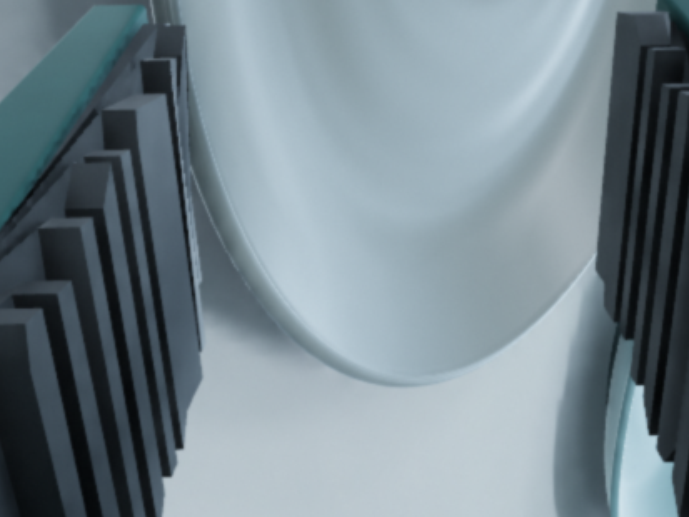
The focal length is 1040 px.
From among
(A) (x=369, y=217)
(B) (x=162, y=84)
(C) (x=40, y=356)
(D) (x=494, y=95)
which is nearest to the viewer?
(C) (x=40, y=356)

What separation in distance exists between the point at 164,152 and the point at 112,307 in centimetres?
1.4

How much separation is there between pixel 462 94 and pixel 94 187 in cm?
13.5

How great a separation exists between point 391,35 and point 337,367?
0.169 ft

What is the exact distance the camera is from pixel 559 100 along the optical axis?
216mm

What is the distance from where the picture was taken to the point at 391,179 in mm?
171

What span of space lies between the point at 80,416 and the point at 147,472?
0.014 metres

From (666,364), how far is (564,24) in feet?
0.497

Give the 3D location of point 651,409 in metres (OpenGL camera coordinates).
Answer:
(0.021, -0.010, -0.070)

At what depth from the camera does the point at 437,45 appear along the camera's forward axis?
0.170m

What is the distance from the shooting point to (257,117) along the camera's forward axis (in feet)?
0.435

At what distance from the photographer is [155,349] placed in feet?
0.209

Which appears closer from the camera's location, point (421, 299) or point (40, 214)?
point (40, 214)

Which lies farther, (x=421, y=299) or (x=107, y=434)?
(x=421, y=299)

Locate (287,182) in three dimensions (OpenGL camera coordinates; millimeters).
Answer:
(-8, 10, -142)

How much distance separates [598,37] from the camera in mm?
222

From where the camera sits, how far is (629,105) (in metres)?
0.074

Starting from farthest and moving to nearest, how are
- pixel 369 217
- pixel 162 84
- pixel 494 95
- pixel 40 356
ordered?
pixel 494 95 → pixel 369 217 → pixel 162 84 → pixel 40 356

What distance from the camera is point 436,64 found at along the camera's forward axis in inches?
6.76

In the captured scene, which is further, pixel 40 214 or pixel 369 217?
pixel 369 217

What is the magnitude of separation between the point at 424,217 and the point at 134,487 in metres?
0.128

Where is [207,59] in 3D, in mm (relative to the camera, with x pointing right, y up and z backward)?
(-15, 22, -114)

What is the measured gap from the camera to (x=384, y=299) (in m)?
0.167
